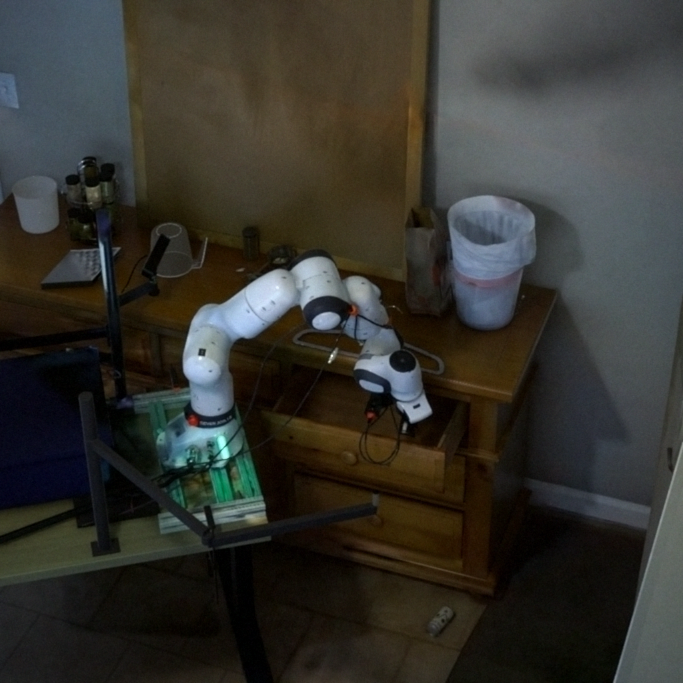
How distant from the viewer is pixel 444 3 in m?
4.234

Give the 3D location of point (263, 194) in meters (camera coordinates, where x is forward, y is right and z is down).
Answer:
(4.691, -0.229, -0.433)

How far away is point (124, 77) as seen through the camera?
4.744 meters

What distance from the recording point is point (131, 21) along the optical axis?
14.851 feet

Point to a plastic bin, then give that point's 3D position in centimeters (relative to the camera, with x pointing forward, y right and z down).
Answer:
(489, 294), at (440.1, 40.8, -13.0)

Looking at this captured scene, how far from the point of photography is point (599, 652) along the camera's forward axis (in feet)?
15.375

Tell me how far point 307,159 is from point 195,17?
509 millimetres

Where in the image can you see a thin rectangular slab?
(77,273)

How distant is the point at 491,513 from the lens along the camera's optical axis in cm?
464.1

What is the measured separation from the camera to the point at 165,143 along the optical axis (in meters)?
4.715

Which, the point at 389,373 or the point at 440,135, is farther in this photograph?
the point at 440,135

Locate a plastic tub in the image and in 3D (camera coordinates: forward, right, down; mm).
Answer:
(39,211), at (4847, -917, -396)

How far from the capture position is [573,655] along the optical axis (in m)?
4.678

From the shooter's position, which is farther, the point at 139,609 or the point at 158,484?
the point at 139,609

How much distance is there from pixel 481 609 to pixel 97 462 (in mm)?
1546

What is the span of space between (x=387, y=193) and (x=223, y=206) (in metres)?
0.531

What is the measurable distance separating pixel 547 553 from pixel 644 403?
584 mm

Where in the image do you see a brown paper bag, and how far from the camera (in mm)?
(433, 244), 4419 mm

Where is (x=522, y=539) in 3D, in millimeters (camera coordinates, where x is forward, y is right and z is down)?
(5054, 574, 629)

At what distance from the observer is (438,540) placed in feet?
15.634

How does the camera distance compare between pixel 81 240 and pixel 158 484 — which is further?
pixel 81 240

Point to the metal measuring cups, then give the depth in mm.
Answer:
(288, 253), 4768 mm
